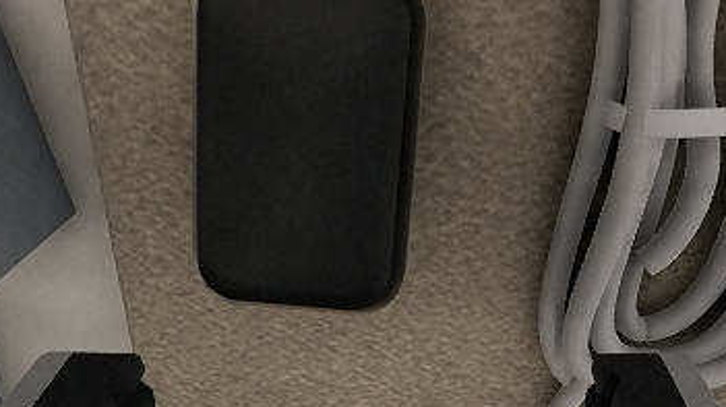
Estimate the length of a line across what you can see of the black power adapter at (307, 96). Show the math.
Actual size: about 4.8 cm
Endpoints: (192, 96), (421, 96)
Size in pixels = 421 - 192 = 229 px
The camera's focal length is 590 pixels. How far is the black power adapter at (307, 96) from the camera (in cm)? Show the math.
Distance = focal length * actual size / size in pixels = 590 * 4.8 / 229 = 12.4 cm
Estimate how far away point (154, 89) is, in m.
0.16
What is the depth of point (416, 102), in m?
0.13
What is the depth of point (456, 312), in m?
0.19
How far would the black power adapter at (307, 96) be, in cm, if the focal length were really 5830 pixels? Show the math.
Distance = focal length * actual size / size in pixels = 5830 * 4.8 / 229 = 122.2 cm
